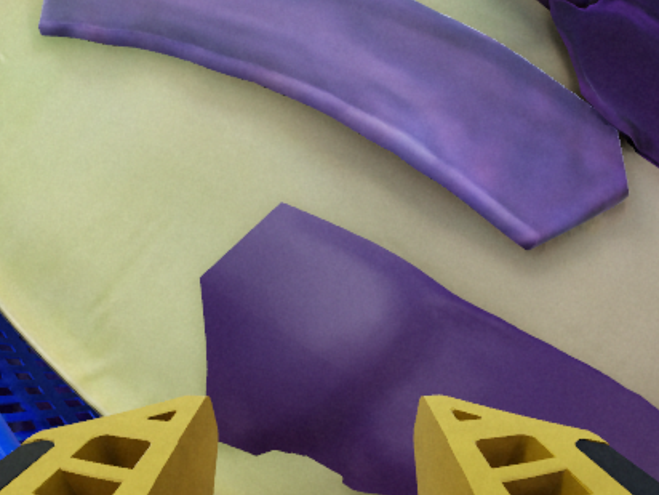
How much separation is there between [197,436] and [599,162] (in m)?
0.254

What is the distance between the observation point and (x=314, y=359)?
0.636 ft

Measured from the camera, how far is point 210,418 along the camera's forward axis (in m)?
0.079

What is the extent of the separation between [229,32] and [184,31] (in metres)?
0.031

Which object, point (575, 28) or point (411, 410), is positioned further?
point (575, 28)

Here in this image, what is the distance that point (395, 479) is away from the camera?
18.2cm

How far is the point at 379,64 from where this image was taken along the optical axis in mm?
226

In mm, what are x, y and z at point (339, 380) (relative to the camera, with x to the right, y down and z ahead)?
(5, 63, 192)

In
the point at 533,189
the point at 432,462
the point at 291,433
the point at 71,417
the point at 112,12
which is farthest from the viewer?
the point at 71,417

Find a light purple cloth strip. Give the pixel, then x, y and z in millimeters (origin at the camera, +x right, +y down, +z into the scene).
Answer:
(202, 18), at (-82, -147, 233)

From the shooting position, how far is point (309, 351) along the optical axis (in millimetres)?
195

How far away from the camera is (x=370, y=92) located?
0.221m

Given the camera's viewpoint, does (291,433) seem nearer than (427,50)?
Yes

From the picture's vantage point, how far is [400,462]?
0.603ft

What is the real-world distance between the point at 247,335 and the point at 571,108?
0.235 m

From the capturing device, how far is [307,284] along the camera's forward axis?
0.670 feet

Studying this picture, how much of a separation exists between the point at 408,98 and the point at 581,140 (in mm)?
112

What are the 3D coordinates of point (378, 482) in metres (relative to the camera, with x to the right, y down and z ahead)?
(0.024, 0.116, 0.183)
